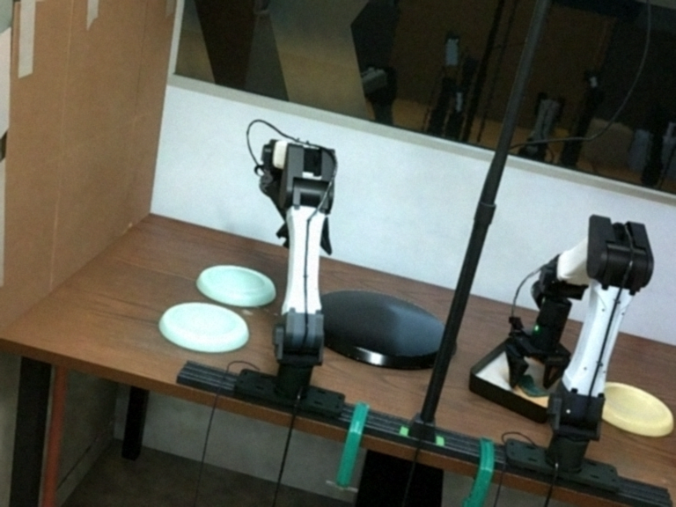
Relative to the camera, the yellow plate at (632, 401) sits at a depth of 1.81 m.
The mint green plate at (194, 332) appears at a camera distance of 1.70 m.
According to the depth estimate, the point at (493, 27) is 2.06 m from the camera.
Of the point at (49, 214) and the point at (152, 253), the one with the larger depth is the point at (152, 253).
